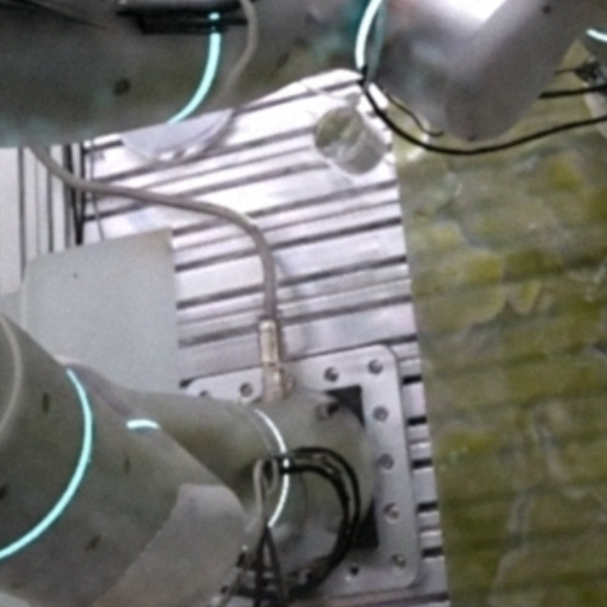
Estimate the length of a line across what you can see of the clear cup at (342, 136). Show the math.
Real size: about 9.5 cm
Opposite edges: (299, 124), (386, 149)
Apparent size = sqrt((386 - 299)^2 + (149 - 124)^2) = 91 px
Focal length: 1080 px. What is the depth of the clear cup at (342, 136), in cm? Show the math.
Distance from the camera = focal length * real size / apparent size = 1080 * 9.5 / 91 = 112.7 cm
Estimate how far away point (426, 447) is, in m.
1.02
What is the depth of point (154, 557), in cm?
57.8
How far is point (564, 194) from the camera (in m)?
1.05
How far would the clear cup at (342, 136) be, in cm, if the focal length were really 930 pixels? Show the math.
Distance from the camera = focal length * real size / apparent size = 930 * 9.5 / 91 = 97.1 cm
